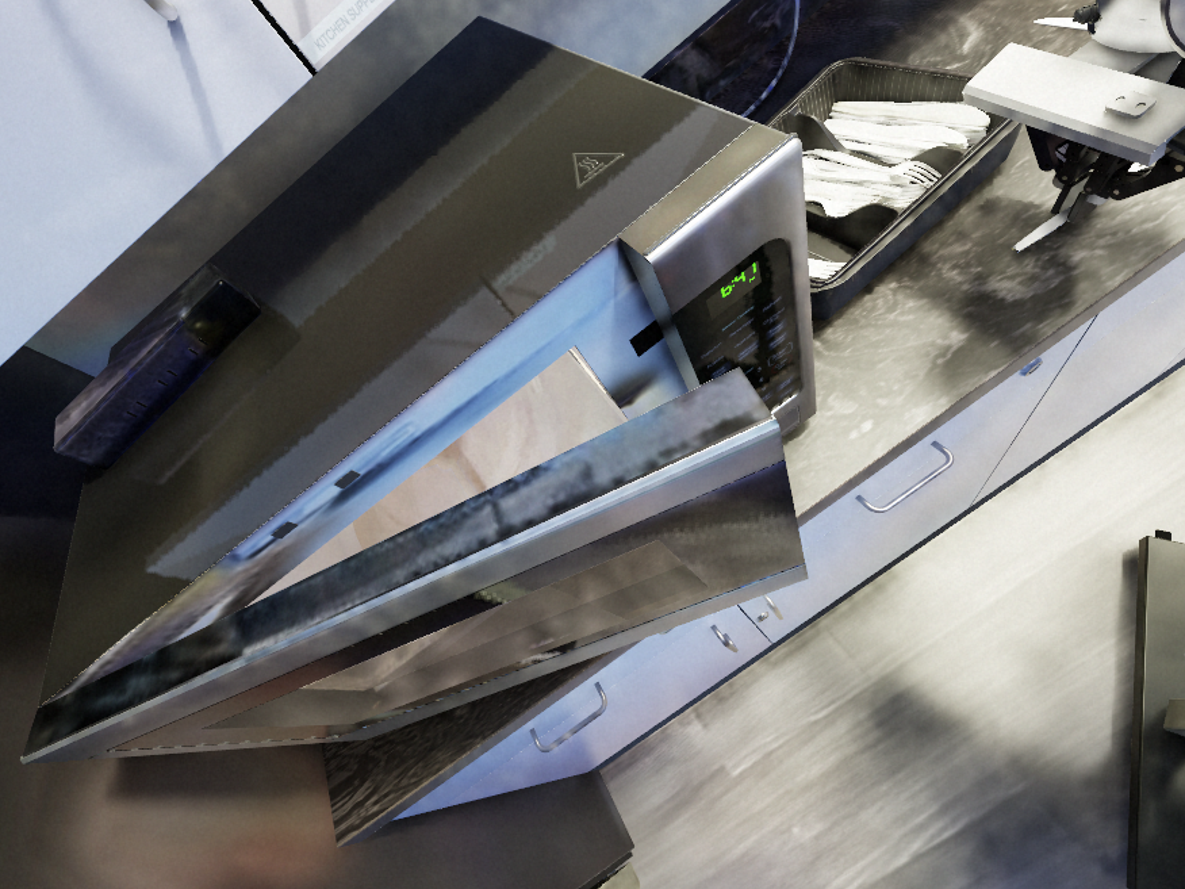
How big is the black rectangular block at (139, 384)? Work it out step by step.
True size ≈ 21.1 cm
Edges: (68, 457), (239, 284)
Size in pixels = √((239 - 68)² + (457 - 284)²) = 243 px
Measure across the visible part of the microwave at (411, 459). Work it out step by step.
True size ≈ 62.7 cm
Edges: (386, 98), (430, 715)
Size in pixels = √((430 - 386)² + (715 - 98)²) = 619 px
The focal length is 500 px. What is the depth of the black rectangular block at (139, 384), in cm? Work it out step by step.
Depth = focal length × true size / size in pixels = 500 × 21.1 / 243 = 43.4 cm
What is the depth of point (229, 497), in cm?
35.1
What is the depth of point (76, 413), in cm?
44.3
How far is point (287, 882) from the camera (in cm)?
48.5
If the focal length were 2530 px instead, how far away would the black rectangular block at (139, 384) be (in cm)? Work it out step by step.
Depth = focal length × true size / size in pixels = 2530 × 21.1 / 243 = 219.7 cm
